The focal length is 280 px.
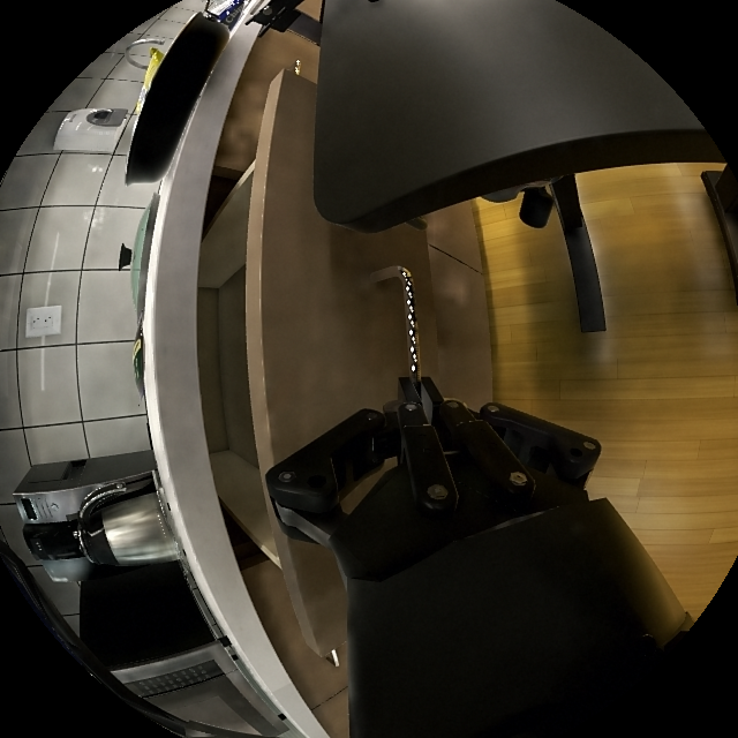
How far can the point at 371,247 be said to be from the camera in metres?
0.177

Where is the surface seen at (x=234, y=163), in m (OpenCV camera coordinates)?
(-0.151, -0.231, 0.236)

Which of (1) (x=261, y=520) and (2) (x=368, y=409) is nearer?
(2) (x=368, y=409)

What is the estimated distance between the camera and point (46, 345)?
0.386 m

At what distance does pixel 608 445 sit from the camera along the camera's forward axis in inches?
22.99

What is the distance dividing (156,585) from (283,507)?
2.364 ft

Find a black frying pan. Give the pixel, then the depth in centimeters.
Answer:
[170, 121], 16.6 centimeters

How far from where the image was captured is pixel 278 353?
129mm

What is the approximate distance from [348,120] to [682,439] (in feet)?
3.163

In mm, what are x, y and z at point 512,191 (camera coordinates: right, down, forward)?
(101, -125, 156)

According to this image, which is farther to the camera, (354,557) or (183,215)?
(183,215)

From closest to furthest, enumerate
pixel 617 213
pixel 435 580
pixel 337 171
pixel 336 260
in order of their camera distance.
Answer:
pixel 435 580 < pixel 337 171 < pixel 336 260 < pixel 617 213

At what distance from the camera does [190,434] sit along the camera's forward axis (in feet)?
0.623

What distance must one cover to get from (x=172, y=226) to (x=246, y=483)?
1.168 feet

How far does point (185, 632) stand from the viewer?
28.6cm

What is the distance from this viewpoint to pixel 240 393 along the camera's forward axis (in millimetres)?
467

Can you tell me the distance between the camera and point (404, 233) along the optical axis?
0.205 meters

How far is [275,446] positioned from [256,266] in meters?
0.086

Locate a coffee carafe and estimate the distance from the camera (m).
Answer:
(108,536), 0.284 m
